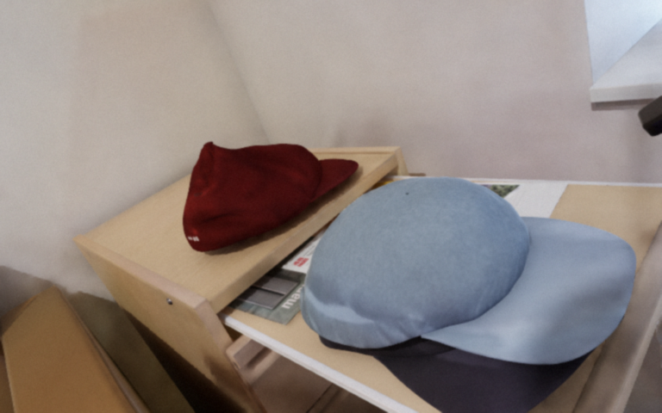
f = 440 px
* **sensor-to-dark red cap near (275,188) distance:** 22 inches
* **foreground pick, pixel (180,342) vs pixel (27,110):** pixel (180,342)
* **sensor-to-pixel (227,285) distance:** 20 inches
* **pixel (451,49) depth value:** 25 inches
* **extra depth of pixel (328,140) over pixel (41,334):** 12 inches
